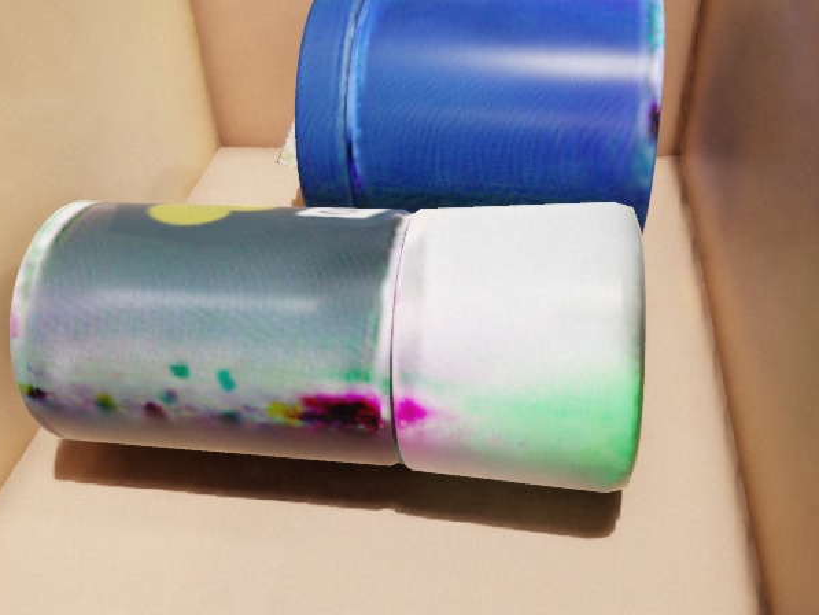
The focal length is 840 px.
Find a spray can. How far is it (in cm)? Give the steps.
Location: (141, 298)
Edges: (204, 450), (215, 204)
Span in the image = sqrt((215 - 204)^2 + (450 - 204)^2) = 246 px
Real span ≈ 6.0 cm
Depth = focal length * real span / span in the image = 840 * 6.0 / 246 = 20.5 cm
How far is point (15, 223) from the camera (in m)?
0.23
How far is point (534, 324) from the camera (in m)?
0.17
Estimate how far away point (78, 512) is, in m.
0.22
